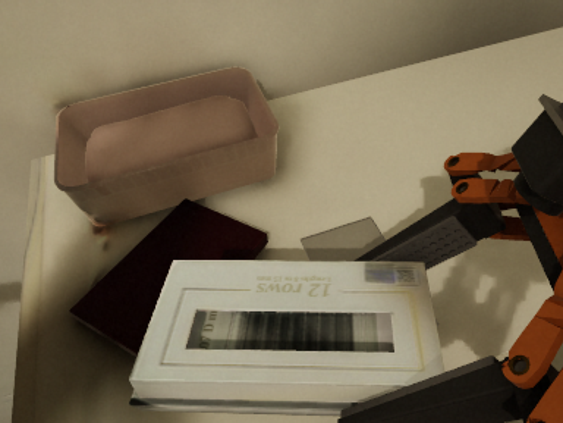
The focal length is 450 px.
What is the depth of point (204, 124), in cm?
34.9
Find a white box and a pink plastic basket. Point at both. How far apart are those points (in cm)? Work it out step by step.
White box: at (304, 409), depth ≈ 17.2 cm
Pink plastic basket: at (119, 137), depth ≈ 34.3 cm
Offset in the image plane ≈ 19.5 cm
Depth offset = 34.3 − 17.2 = 17.1 cm
Distance = √(offset in the image plane² + depth offset²) = √(19.5² + 17.1²) = 25.9 cm
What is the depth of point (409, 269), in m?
0.20
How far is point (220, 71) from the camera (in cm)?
38.0
